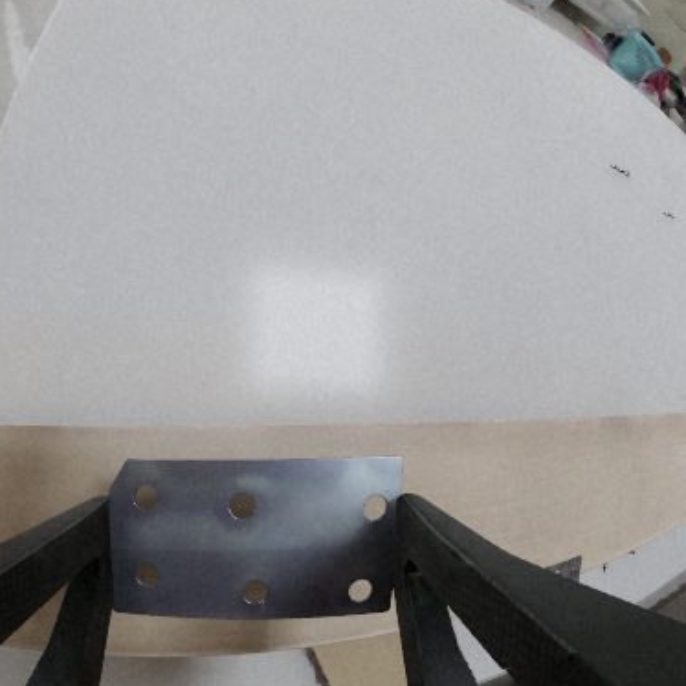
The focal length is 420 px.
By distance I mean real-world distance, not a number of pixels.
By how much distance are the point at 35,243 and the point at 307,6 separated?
0.896ft

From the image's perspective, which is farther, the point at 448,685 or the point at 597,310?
the point at 597,310

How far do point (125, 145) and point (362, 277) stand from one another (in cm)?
15.0

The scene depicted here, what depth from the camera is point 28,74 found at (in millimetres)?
177

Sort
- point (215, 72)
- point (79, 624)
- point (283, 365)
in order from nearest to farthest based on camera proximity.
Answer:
point (79, 624) → point (283, 365) → point (215, 72)

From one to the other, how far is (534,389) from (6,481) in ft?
0.918

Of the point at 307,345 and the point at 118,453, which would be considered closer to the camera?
the point at 118,453

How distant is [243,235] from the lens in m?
0.203

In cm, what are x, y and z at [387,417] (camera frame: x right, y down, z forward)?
(2.3, 3.8, 21.1)

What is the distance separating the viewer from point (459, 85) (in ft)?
0.962

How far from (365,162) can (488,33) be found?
279 mm

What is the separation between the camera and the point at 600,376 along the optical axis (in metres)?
0.283

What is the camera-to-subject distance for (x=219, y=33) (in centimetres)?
22.8

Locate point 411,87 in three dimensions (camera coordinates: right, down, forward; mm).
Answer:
(58, -191, 272)

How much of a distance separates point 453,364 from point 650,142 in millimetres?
531

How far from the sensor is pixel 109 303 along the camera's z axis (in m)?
0.174

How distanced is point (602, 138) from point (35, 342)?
1.765ft

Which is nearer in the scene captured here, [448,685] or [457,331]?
[448,685]

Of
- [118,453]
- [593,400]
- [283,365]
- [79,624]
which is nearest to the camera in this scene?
[79,624]

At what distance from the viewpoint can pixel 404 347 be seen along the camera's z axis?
0.729 feet

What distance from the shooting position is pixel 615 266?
31.9cm

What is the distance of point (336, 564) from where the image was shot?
8.0 cm

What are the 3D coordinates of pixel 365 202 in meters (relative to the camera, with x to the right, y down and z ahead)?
(0.015, -0.081, 0.233)
